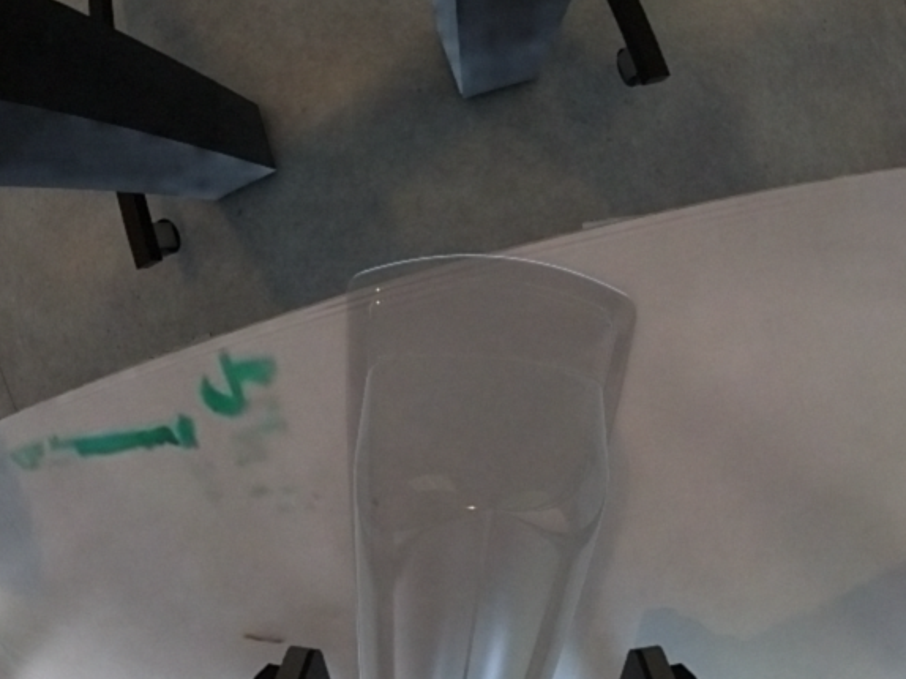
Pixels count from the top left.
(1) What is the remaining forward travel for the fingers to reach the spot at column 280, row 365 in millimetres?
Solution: 24 millimetres
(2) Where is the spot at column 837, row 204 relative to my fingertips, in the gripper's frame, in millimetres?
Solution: 92 millimetres to the right; 111 millimetres up; 24 millimetres forward
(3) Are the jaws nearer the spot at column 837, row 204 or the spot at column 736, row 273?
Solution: the spot at column 736, row 273
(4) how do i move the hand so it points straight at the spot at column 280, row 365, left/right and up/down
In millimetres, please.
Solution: 44 millimetres to the left; 70 millimetres up
